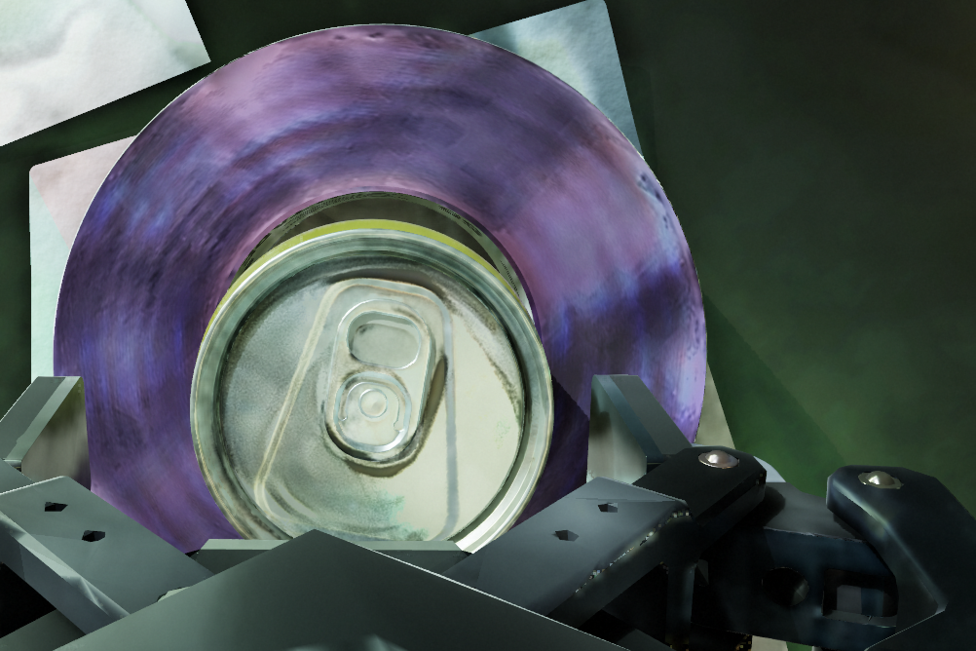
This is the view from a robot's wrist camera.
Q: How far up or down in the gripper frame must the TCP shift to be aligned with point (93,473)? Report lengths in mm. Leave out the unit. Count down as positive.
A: 37
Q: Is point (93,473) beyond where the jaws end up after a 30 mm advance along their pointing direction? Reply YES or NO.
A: YES.
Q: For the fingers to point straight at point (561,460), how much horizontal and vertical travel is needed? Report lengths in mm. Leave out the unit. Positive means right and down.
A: (51, 33)
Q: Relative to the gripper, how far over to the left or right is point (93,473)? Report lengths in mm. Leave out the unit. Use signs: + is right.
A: -59
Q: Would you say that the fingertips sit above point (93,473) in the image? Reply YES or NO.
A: YES.
